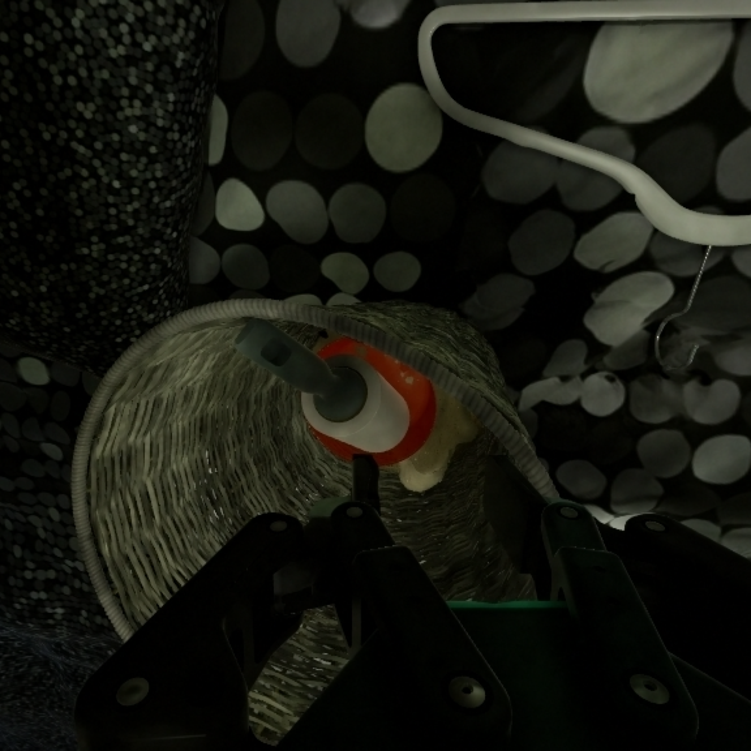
- Find how much the white clothes hanger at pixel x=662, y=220 is above or below the end effector axis, per the wrist camera. Answer in cm.
= 9.9 up
- What left/right and up/down correction puts the spot at pixel x=304, y=239 dead ahead of the jaws (cm)?
= 6.2 to the left, then 9.0 up
- Do you know how far the fingertips are from the spot at pixel x=174, y=425 (cm)?
= 21.9
- left shift needed to align gripper with the white clothes hanger? Return a boolean.
= False
